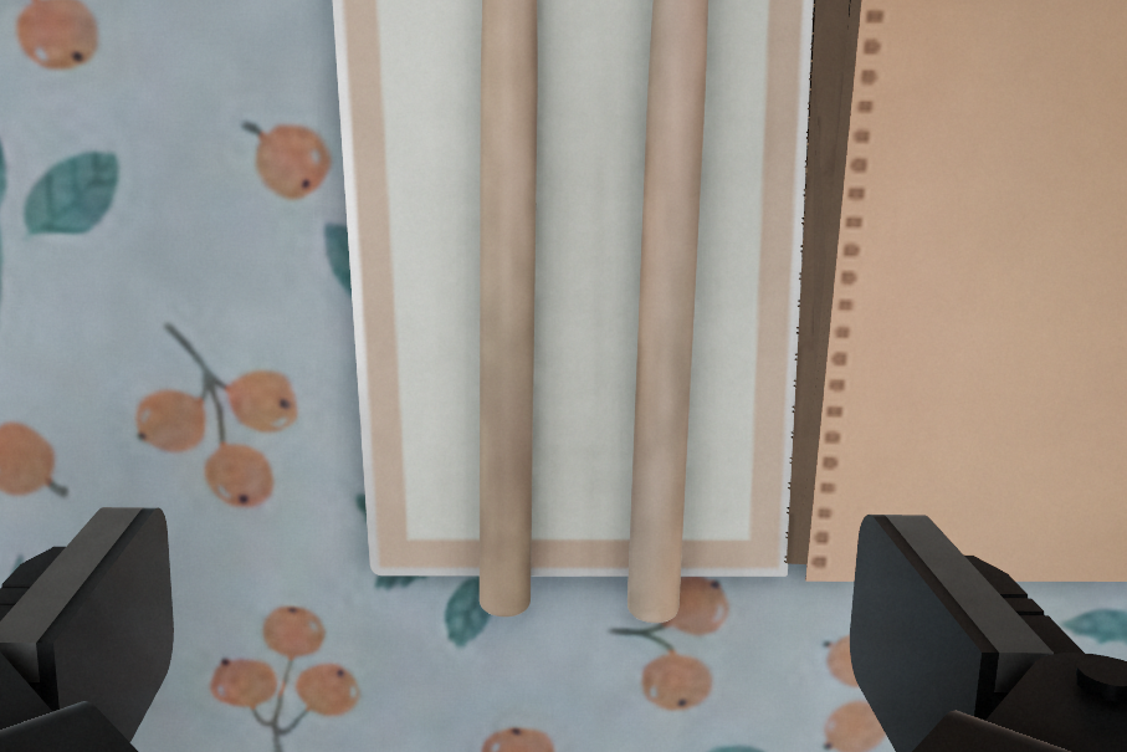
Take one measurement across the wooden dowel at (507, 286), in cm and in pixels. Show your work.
Physical size ≈ 1.6 cm
Edges: (479, 286), (535, 286)
Apparent size = 535 - 479 = 56 px
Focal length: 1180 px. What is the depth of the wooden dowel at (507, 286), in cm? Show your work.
Depth = focal length × physical size / apparent size = 1180 × 1.6 / 56 = 33.7 cm
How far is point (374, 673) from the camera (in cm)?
40.7
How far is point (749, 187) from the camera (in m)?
0.36
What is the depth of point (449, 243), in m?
0.36
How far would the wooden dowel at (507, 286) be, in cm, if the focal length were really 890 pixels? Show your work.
Depth = focal length × physical size / apparent size = 890 × 1.6 / 56 = 25.4 cm
